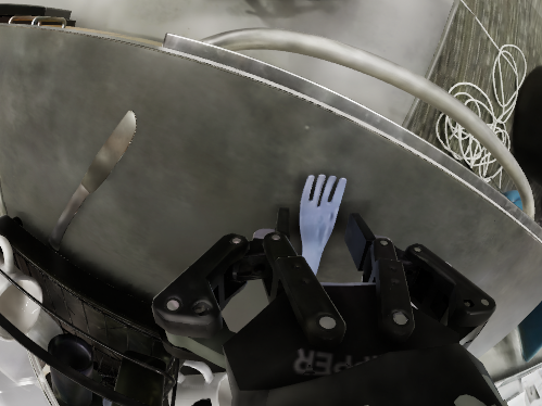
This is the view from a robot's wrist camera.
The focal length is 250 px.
The actual distance between the pouf near <541, 128> and the table knife near <87, 184> is close to 61.5 in.
The distance from the camera to the table knife near <87, 184> is 6.7 in.
Straight-line distance, the spot at <305, 113> to the blue plastic fork near <312, 226>: 3.1 in.
The spot at <442, 50> lies at a distance from the spot at <115, 327> of about 52.6 in.
The z-distance from the camera to the pouf near <541, 128> is 26.3 in.
The camera depth at the spot at <20, 205> is 7.6 in.
For the spot at <322, 33> versus the blue plastic fork near <312, 226>, the deeper object is the spot at <322, 33>.
